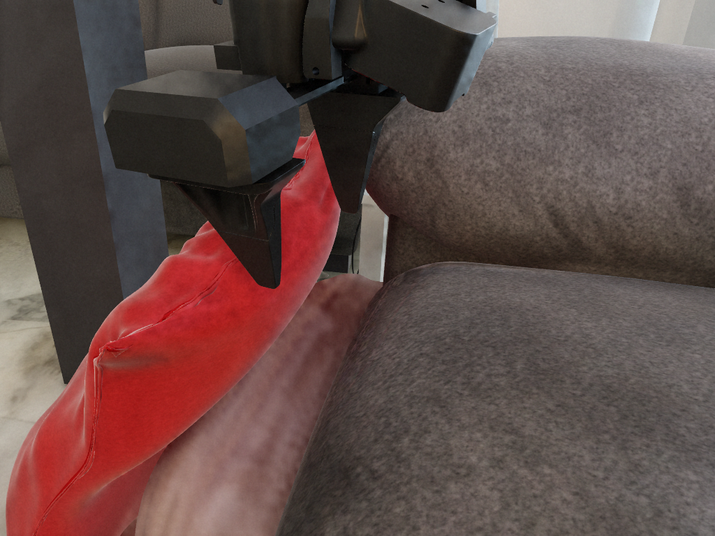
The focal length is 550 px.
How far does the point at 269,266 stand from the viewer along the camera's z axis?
0.249 metres

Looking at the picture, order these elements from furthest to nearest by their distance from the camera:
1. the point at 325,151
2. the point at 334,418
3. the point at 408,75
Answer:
the point at 325,151 → the point at 334,418 → the point at 408,75

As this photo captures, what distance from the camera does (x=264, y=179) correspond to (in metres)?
0.197

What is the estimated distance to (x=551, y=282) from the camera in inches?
14.68

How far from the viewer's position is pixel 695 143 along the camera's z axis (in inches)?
14.37

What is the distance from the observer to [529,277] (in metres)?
0.383

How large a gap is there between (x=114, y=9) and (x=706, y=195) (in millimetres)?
718

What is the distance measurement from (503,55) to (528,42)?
1.97 inches

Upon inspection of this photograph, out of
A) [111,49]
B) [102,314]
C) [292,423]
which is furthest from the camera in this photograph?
[102,314]

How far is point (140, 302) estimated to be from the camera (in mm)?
288

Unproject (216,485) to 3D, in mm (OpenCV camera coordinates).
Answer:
(-97, 149, 374)

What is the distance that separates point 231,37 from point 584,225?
145.5 cm

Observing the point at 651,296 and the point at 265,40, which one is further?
the point at 651,296

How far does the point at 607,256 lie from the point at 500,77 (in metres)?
0.153

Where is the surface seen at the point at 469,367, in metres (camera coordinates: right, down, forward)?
(0.057, 0.051, 0.278)

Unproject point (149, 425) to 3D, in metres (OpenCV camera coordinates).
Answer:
(-0.128, 0.097, 0.337)

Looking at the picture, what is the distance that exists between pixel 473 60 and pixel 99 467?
1.073 feet

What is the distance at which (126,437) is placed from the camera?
1.099ft

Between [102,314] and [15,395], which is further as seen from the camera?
[15,395]

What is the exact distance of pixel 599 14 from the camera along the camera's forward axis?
1.867 metres

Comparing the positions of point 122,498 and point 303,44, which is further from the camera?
point 122,498

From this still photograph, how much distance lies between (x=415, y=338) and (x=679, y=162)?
214 mm

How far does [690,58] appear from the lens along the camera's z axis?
0.436 m
